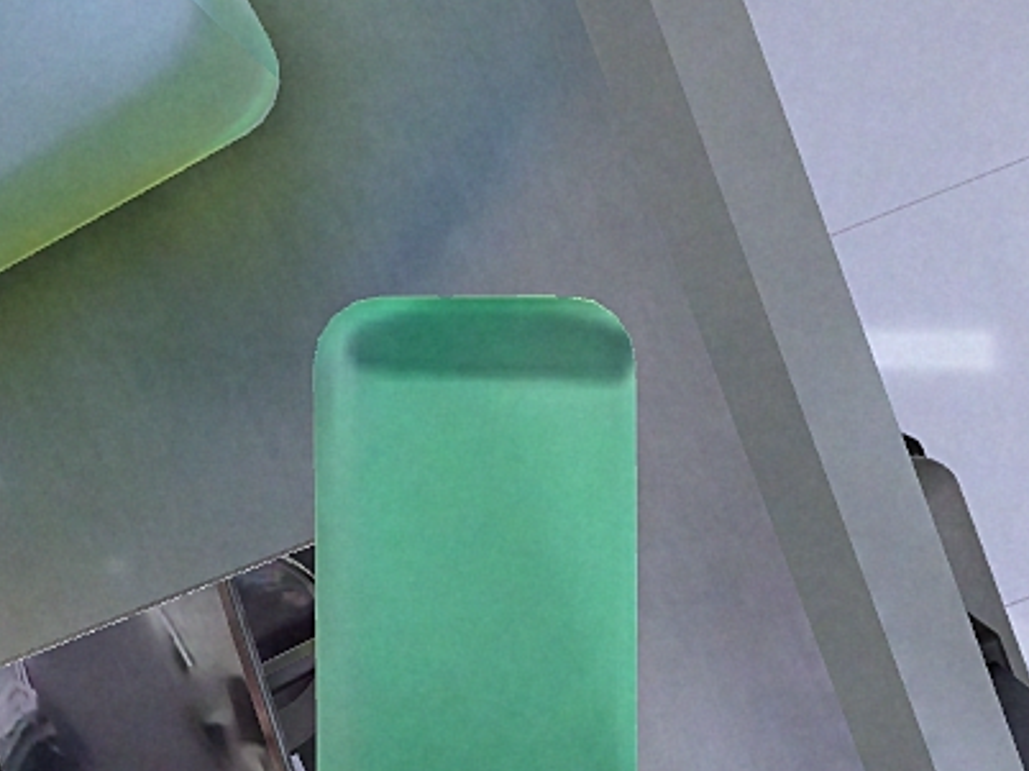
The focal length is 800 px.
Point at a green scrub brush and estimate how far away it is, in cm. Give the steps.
Location: (515, 633)
Edge pixels: (318, 660), (637, 660)
Apparent size = 637 - 318 = 319 px
True size ~ 4.5 cm
Distance from the camera = focal length * true size / apparent size = 800 * 4.5 / 319 = 11.3 cm
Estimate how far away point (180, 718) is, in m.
0.46
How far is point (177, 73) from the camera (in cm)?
16.9
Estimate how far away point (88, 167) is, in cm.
19.5
